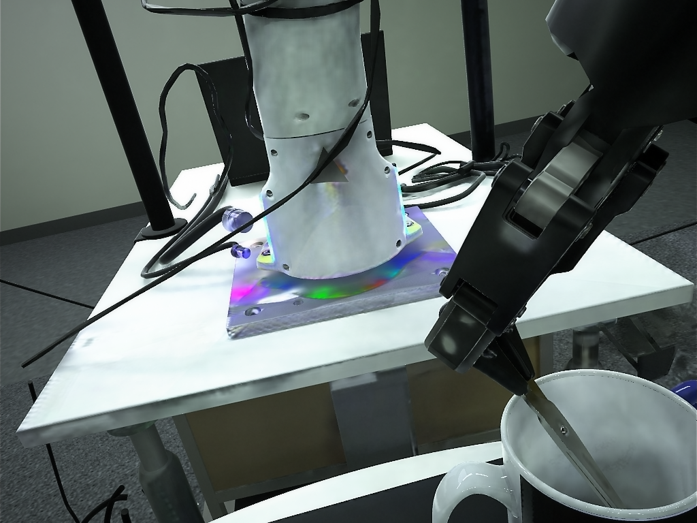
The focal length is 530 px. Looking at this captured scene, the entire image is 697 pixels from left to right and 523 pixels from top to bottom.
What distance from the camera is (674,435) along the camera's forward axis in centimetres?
25.1

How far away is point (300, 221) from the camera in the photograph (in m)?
0.520

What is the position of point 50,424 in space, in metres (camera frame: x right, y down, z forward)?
(-0.251, 0.137, 0.443)

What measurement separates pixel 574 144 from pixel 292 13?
0.339 metres

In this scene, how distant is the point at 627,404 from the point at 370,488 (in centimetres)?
17.6

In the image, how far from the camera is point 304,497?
1.183 feet

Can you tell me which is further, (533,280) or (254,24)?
(254,24)

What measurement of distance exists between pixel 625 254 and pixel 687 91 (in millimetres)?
454

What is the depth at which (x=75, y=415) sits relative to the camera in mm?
449

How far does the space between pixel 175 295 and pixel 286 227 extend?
0.627 feet

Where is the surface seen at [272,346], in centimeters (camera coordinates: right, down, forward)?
(-7.1, 8.0, 49.5)

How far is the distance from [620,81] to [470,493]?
18.2 cm

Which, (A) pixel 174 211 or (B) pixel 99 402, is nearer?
(B) pixel 99 402

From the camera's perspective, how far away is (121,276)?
2.344ft

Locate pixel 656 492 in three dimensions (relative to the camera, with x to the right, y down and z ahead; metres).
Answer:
(0.161, 0.121, 0.274)

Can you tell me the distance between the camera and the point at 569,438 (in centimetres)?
23.7

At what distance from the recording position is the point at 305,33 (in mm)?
439

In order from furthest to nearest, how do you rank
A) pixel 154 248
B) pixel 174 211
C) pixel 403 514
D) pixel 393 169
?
pixel 174 211
pixel 154 248
pixel 393 169
pixel 403 514

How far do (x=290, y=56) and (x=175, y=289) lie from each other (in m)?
0.330

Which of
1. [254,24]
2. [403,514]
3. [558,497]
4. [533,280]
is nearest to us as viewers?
[533,280]

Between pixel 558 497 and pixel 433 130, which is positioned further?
pixel 433 130

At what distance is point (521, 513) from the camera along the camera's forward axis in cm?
23.7

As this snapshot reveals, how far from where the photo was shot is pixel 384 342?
1.542 ft
